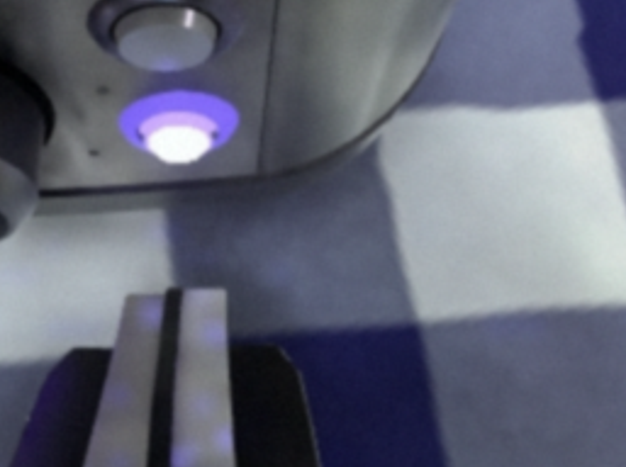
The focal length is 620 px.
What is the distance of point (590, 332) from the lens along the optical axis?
0.120m

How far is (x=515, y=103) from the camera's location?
5.16 inches

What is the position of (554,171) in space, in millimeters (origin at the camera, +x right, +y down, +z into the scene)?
(43, -11, 128)

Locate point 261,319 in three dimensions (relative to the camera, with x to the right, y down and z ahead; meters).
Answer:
(-0.011, 0.016, 0.111)

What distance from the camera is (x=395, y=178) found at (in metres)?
0.123

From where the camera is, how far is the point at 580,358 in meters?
0.118

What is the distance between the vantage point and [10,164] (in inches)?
2.43

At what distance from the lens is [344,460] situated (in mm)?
106

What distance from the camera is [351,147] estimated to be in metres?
0.102

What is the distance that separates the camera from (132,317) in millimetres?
58

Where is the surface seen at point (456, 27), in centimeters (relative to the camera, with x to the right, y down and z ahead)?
(2.7, -4.1, 13.4)

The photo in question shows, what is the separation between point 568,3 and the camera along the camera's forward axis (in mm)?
140
